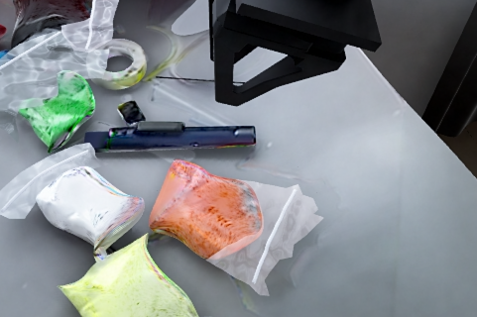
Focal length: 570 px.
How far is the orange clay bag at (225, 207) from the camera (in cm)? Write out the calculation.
Actual size ≈ 8.9 cm
Opposite edges: (167, 173), (293, 248)
Apparent size = √((293 − 167)² + (248 − 173)²) = 147 px
Distance = focal length × actual size / apparent size = 570 × 8.9 / 147 = 34.5 cm
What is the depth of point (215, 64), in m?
0.287
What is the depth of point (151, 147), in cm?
36.5
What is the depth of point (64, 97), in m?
0.370
